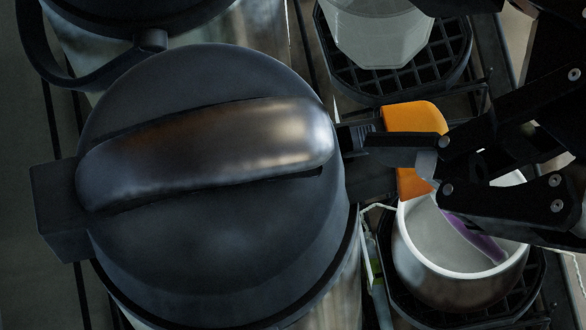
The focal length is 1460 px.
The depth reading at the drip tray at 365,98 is 39.4 inches.
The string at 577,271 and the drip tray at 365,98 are 7.2 inches apart.
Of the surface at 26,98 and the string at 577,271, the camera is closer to the string at 577,271.
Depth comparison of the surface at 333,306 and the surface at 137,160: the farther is the surface at 333,306.
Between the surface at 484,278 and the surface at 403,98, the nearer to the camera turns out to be the surface at 484,278.
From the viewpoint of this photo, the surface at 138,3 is 30.7 inches away.
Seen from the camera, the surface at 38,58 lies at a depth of 34.9 inches.
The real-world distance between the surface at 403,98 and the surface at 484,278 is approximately 7.3 inches.
